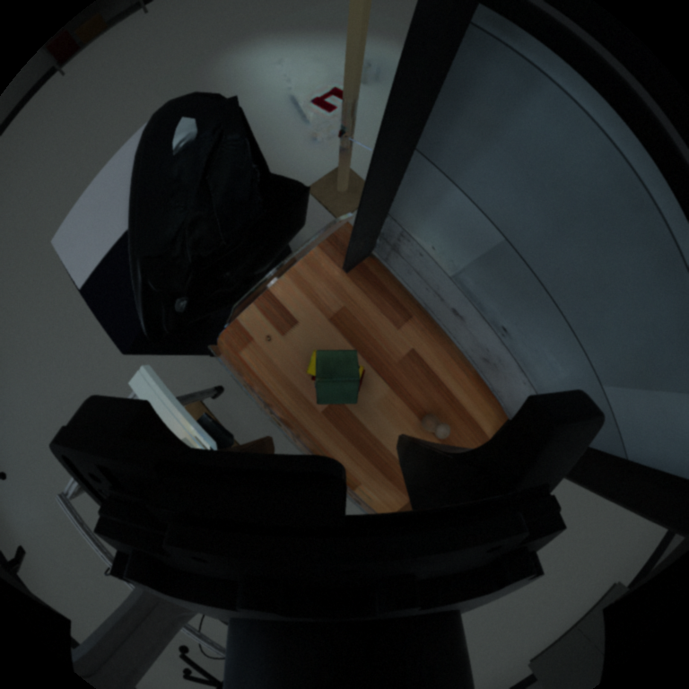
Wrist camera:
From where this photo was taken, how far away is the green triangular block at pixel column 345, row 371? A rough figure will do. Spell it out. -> twenty centimetres
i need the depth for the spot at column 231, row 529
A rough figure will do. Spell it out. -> three centimetres
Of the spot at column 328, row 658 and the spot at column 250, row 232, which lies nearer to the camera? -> the spot at column 328, row 658
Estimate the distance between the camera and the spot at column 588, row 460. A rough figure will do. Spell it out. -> twenty-one centimetres
